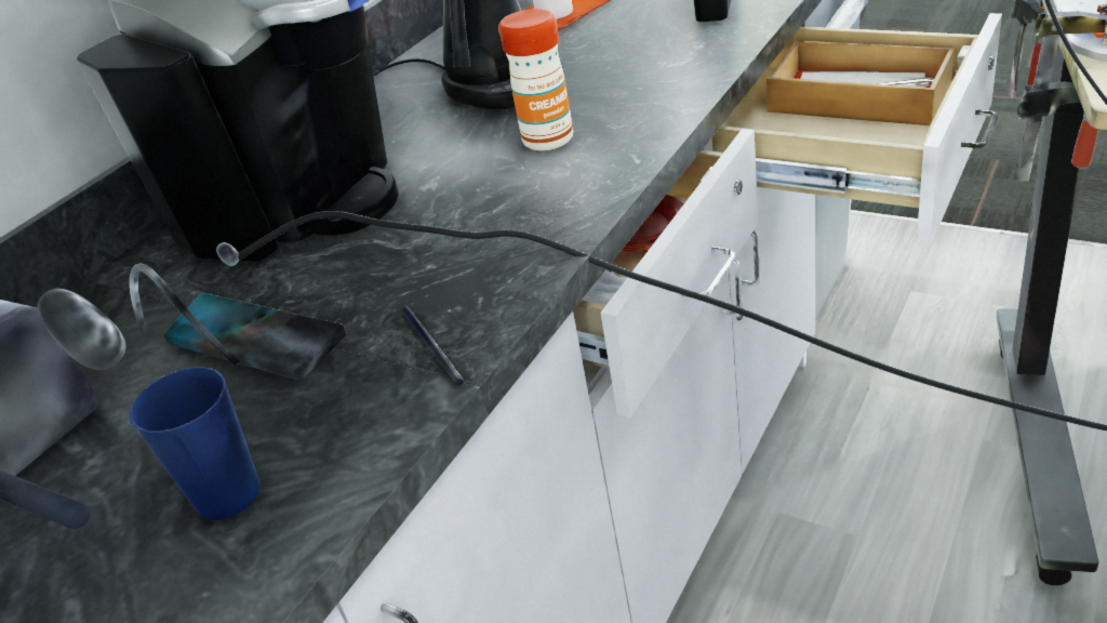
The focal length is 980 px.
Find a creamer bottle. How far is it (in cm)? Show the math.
Position in the image: (535, 73)
Opposite edges: (532, 55), (550, 149)
Apparent span = sqrt((550 - 532)^2 + (149 - 55)^2) = 96 px
True span ≈ 13.0 cm
Depth = focal length * true span / apparent span = 980 * 13.0 / 96 = 132.7 cm
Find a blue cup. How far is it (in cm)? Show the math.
Position in the image: (209, 426)
Opposite edges: (160, 377), (252, 502)
Apparent span = sqrt((252 - 160)^2 + (502 - 377)^2) = 155 px
True span ≈ 13.5 cm
Depth = focal length * true span / apparent span = 980 * 13.5 / 155 = 85.4 cm
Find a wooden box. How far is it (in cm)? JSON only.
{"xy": [789, 93], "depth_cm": 157.3}
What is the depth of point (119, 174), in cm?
124.4
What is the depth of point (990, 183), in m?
2.611
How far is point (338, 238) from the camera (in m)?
1.212
